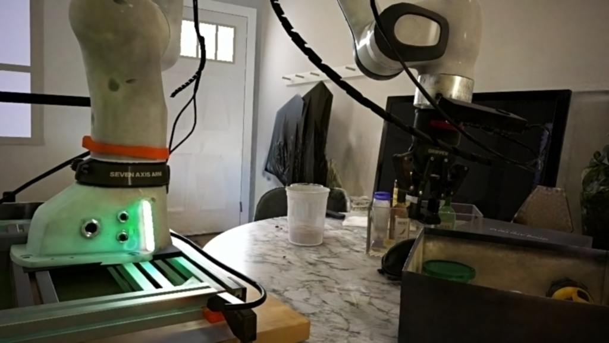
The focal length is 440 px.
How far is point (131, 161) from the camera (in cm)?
64.0
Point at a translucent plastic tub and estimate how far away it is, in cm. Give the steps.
Location: (308, 213)
Edges: (287, 215), (325, 215)
Span in the image = 325 - 287 = 38 px
Actual span: about 9.8 cm
Distance = focal length * actual span / span in the image = 440 * 9.8 / 38 = 113.5 cm
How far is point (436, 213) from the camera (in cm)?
70.0
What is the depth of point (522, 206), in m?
1.581
